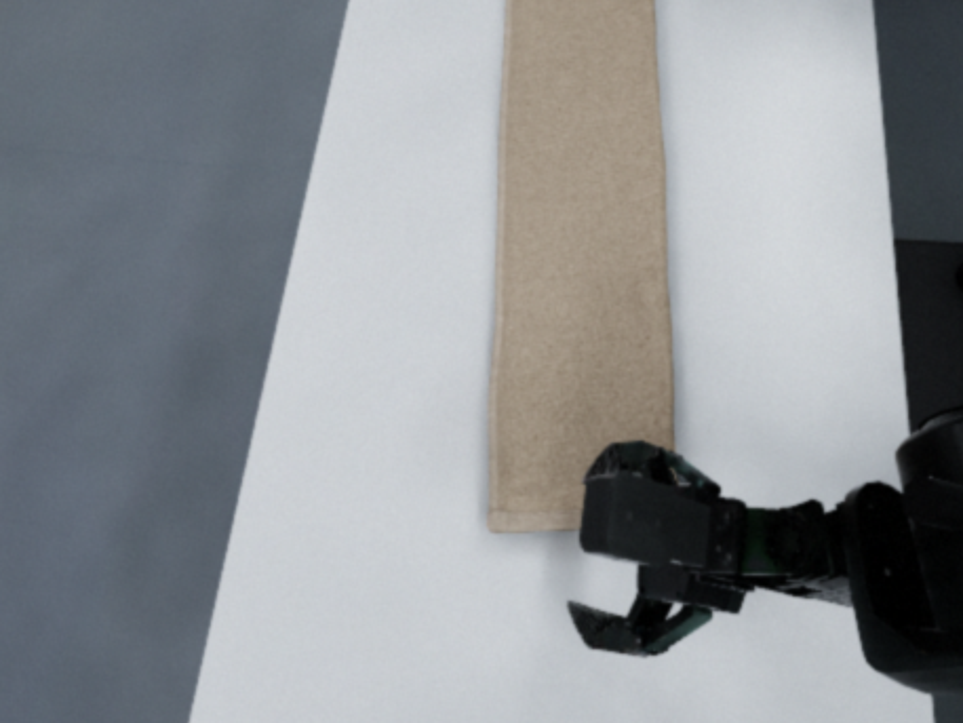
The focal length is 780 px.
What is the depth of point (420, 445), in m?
0.735
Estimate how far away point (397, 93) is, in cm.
88.9
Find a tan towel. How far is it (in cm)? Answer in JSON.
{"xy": [551, 291], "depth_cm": 76.6}
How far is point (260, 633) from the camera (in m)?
0.687
